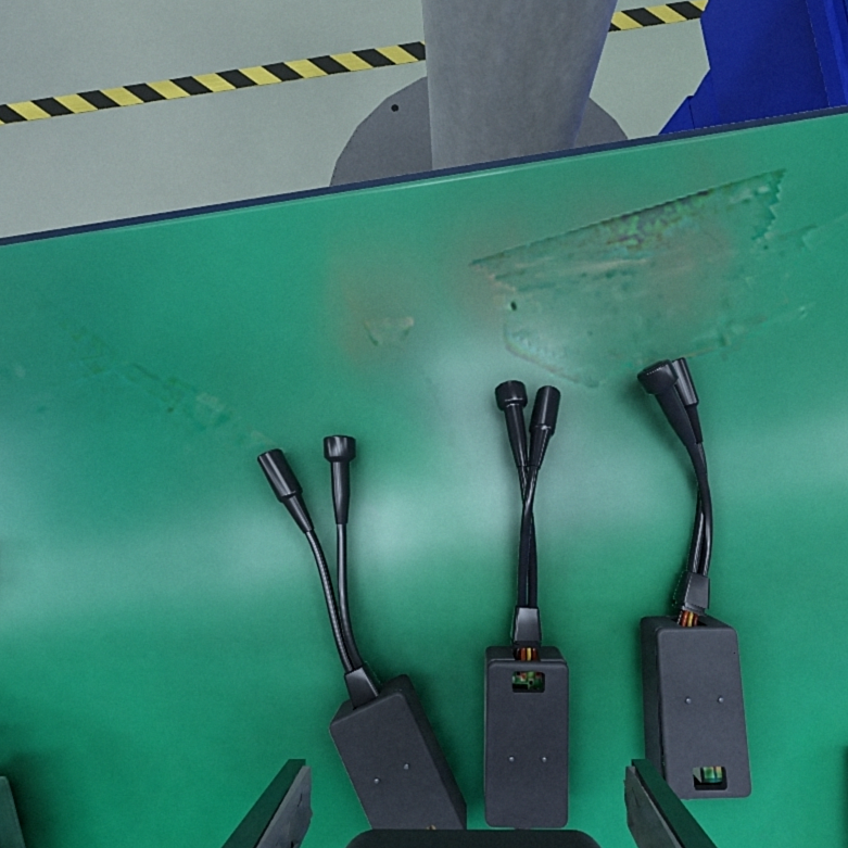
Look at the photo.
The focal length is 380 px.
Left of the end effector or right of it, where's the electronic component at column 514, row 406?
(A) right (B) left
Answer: A
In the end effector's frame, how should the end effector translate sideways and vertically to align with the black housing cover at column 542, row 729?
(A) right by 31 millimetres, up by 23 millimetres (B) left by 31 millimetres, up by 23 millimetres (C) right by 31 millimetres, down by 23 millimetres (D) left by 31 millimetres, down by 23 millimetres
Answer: C
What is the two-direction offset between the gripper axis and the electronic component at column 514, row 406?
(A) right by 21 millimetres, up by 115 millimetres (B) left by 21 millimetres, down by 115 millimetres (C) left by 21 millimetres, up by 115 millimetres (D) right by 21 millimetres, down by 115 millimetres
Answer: A
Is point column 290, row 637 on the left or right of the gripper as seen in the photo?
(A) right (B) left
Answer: B
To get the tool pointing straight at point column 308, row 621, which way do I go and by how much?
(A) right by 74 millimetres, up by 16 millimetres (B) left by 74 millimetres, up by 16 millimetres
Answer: B
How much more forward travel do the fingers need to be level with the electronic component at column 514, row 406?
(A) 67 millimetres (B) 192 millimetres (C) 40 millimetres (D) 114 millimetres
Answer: A
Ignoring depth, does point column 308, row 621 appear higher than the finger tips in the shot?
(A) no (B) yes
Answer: B
